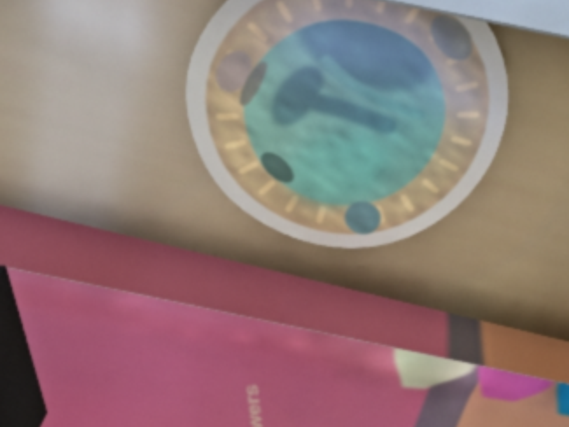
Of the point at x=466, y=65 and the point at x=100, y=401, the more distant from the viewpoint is the point at x=100, y=401.
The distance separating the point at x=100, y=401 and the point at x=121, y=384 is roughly 0.7 cm.
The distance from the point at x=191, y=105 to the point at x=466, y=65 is 5.4 cm.
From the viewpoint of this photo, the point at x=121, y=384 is 20.0 cm away.
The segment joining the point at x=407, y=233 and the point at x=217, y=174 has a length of 4.2 cm.
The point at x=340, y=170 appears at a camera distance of 18.6 cm.
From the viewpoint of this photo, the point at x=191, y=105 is 18.1 cm away.
